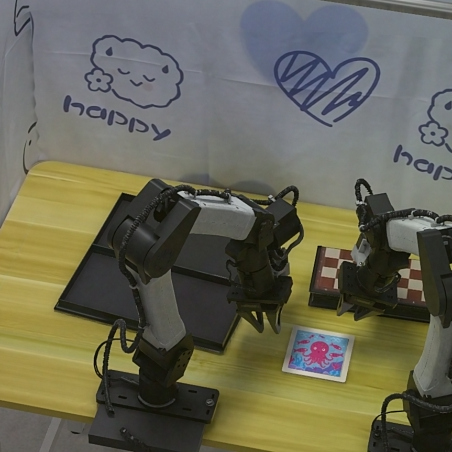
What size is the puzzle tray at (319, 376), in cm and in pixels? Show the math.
Real size ≈ 11.0 cm
Opposite edges: (287, 348), (349, 359)
Size in pixels = sqrt((349 - 287)^2 + (359 - 348)^2) = 63 px
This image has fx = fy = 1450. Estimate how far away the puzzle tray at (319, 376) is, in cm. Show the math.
Distance from the camera = focal length * real size / size in pixels = 1450 * 11.0 / 63 = 253.2 cm
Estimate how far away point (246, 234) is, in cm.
231.8
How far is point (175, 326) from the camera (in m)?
2.305
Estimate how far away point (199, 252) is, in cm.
271.4
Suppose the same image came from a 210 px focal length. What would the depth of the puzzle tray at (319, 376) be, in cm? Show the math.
Distance from the camera = focal length * real size / size in pixels = 210 * 11.0 / 63 = 36.7 cm
